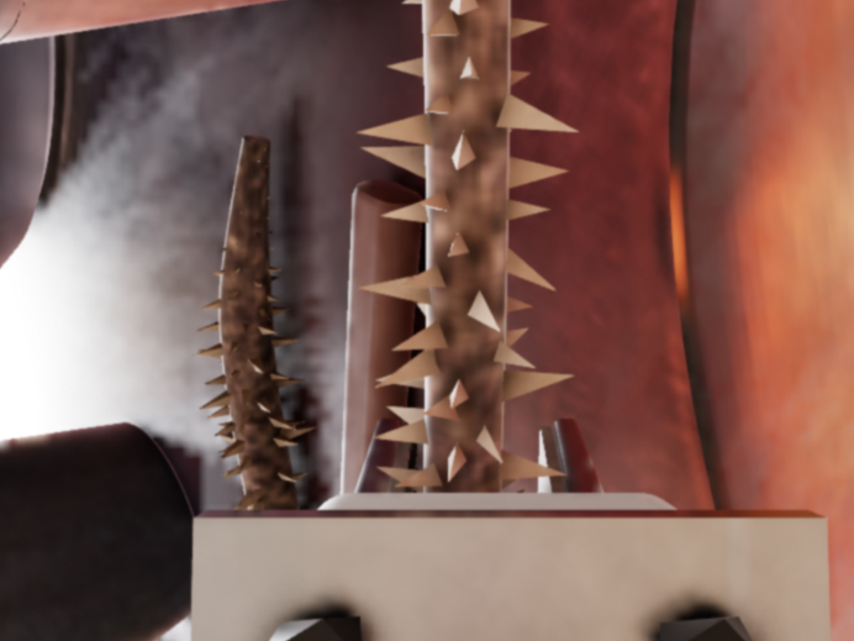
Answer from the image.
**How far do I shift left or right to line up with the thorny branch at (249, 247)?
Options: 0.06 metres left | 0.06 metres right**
0.06 metres left

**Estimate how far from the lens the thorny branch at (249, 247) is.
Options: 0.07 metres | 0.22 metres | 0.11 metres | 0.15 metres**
0.22 metres

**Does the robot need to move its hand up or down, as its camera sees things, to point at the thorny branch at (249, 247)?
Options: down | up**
up

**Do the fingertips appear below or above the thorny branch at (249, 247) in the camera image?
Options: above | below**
below

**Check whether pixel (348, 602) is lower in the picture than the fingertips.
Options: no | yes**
yes

